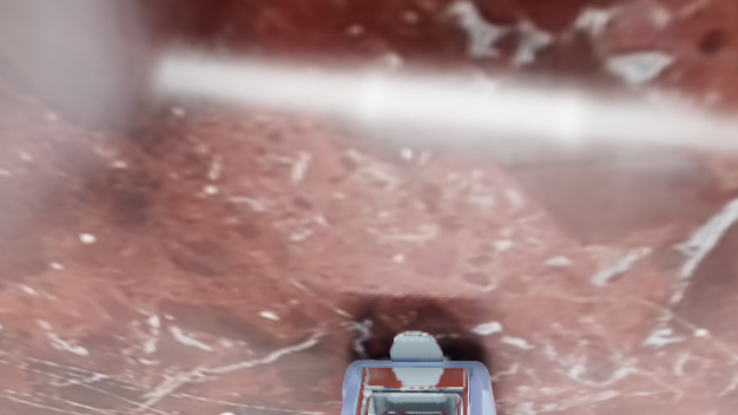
Prompt: Camera-wise, the surface at <468, 26> or the surface at <346, 392>, which is closer?
Response: The surface at <468, 26>.

Prompt: Tell me the distance from the viewpoint to the surface at <73, 318>. [metres] Roughly is fine.
Response: Approx. 0.11 meters.

Prompt: What depth would a depth sensor at the camera report for the surface at <363, 192>? [metres] Roughly is fine.
Response: Approx. 0.08 meters.

Prompt: Range to the surface at <641, 186>? [metres] Roughly is fine.
Response: Approx. 0.08 meters.

Prompt: What is the Euclidean distance between the surface at <641, 186> and the surface at <363, 192>? [metres] Roughly is fine.
Response: Approx. 0.04 meters.

Prompt: Estimate depth: the surface at <717, 168>. [metres] Roughly is fine.
Response: Approx. 0.07 meters.

Prompt: The surface at <380, 80> is how far from the camera? [metres] Roughly is fine.
Response: Approx. 0.07 meters.

